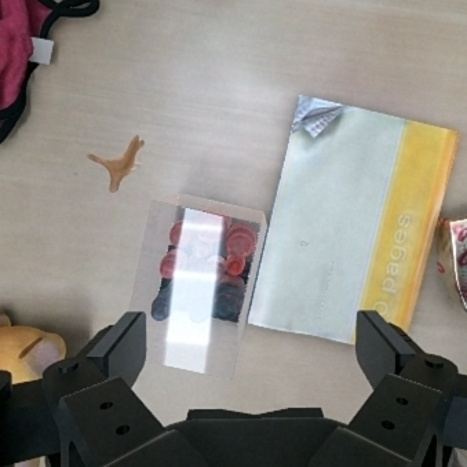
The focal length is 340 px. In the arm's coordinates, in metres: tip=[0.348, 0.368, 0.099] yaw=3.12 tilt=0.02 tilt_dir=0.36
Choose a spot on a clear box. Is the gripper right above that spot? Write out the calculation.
Clear box: pixel (190, 258)
Spot straight below the gripper: (253, 269)
Error right in the image ≈ -0.042 m
Error up in the image ≈ 0.008 m
Image right, in the arm's axes = (cos(yaw), sin(yaw)) = (cos(3.12), sin(3.12)) = (-1.000, 0.022)
Image up, in the arm's axes = (-sin(yaw), cos(yaw)) = (-0.022, -1.000)
Move = error right × image right + error up × image up = -0.042 × (-1.000, 0.022) + 0.008 × (-0.022, -1.000) = (0.042, -0.009) m
Goal = tip + move = (0.348, 0.368) + (0.042, -0.009) = (0.390, 0.359) m
Length of the move = √(0.042² + (-0.009)²) = 0.043 m
Lined up (within 0.02 m)? 0.043 ≥ 0.02, so no
